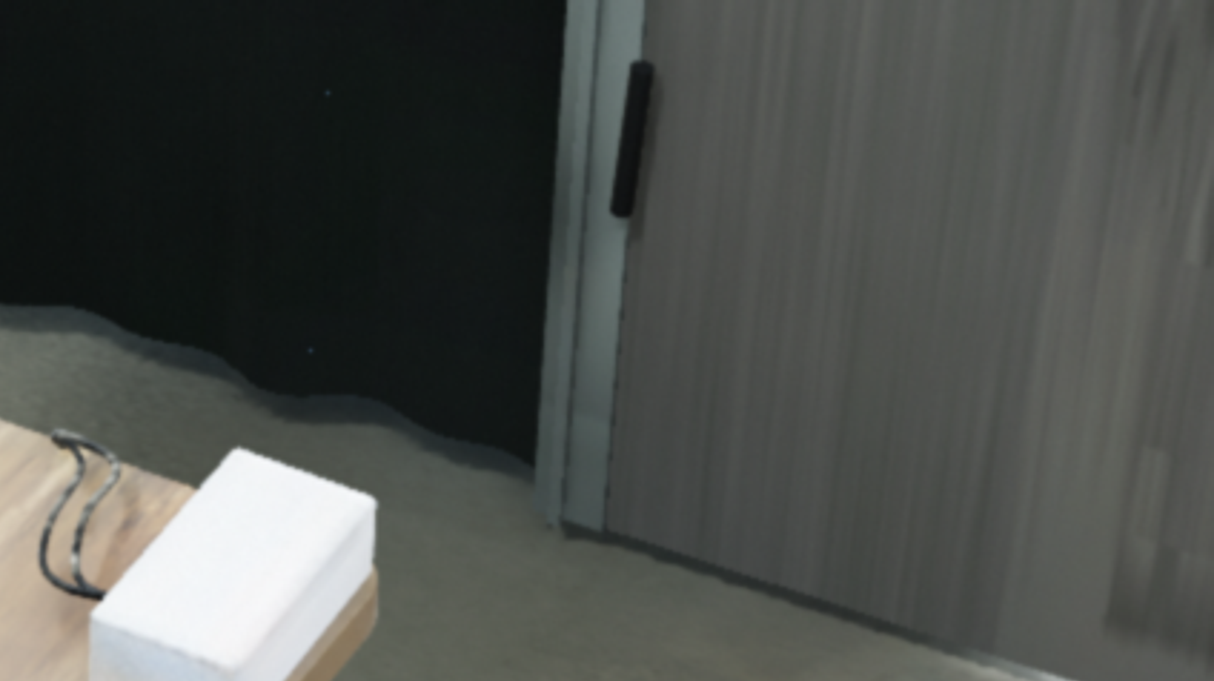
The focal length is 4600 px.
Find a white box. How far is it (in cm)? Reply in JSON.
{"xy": [196, 625], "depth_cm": 200.9}
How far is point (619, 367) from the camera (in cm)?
346.4
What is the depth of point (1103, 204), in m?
3.181
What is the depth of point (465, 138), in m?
3.442
